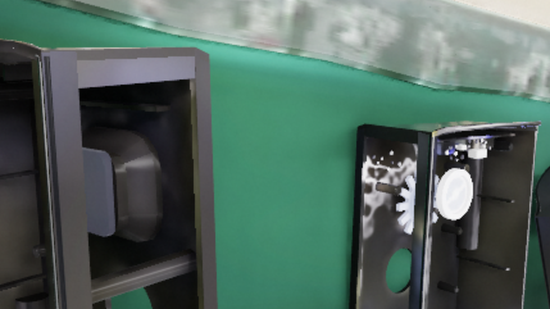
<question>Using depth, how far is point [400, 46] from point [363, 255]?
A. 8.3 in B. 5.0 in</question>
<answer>B. 5.0 in</answer>
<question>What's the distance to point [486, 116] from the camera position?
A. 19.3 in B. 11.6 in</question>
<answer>A. 19.3 in</answer>
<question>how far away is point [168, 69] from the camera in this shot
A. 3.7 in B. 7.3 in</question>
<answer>B. 7.3 in</answer>
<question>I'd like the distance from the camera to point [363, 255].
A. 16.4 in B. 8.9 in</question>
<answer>A. 16.4 in</answer>
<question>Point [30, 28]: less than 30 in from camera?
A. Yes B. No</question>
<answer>A. Yes</answer>
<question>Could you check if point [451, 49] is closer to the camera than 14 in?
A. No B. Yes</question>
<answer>A. No</answer>
